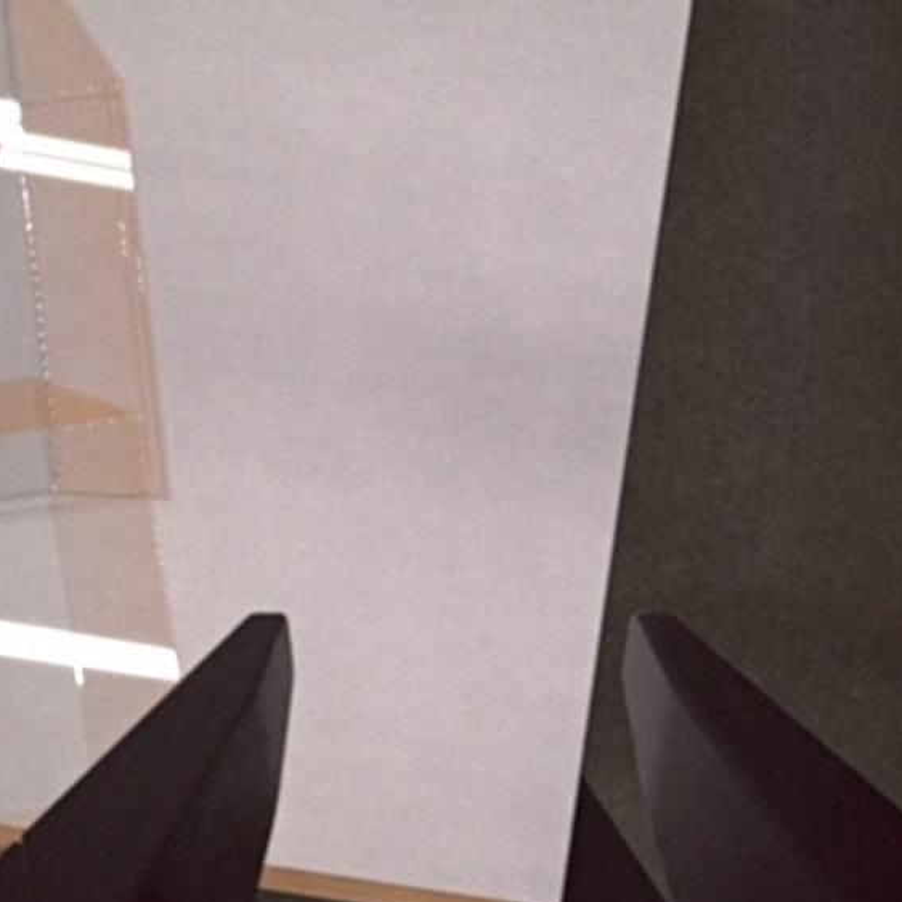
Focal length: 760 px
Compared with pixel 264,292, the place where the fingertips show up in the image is lower.
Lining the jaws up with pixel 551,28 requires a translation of 5.2 cm right and 6.7 cm up.
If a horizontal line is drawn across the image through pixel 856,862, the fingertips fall above it.
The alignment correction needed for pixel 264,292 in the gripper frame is 7.9 cm left and 3.7 cm down.
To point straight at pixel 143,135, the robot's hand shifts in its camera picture up.
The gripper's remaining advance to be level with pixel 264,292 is 27.0 cm.
